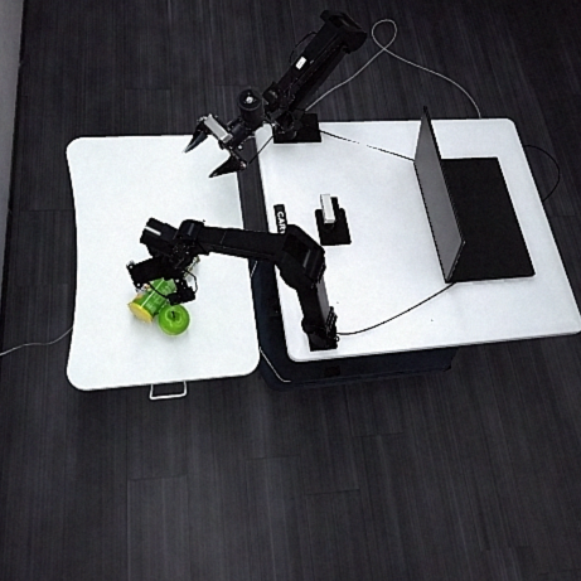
Prompt: Do you think the point at (x=504, y=359) or the laptop near (x=488, y=217) is closer to the camera? Answer in a sentence.
Response: Between the laptop near (x=488, y=217) and the point at (x=504, y=359), the nearer to the camera turns out to be the laptop near (x=488, y=217).

Prompt: From the camera, how far is the point at (x=199, y=208)? Answer in a sentence.
Response: As far as I can tell, the point at (x=199, y=208) is 1.75 m from the camera.

Prompt: At what distance from the camera does the point at (x=51, y=495) appear? Answer in a sentence.
Response: The range from the camera to the point at (x=51, y=495) is 2.03 m.

Prompt: What's the distance to the green apple near (x=180, y=319) from the camera position? Answer in a sentence.
Response: The distance from the camera to the green apple near (x=180, y=319) is 1.55 m.

Prompt: What's the camera's distance to the point at (x=182, y=335)? Answer in a sentence.
Response: The point at (x=182, y=335) is at a depth of 1.61 m.

Prompt: depth from camera for the point at (x=391, y=435)
Answer in a sentence.
Response: Seen from the camera, the point at (x=391, y=435) lies at a depth of 2.28 m.

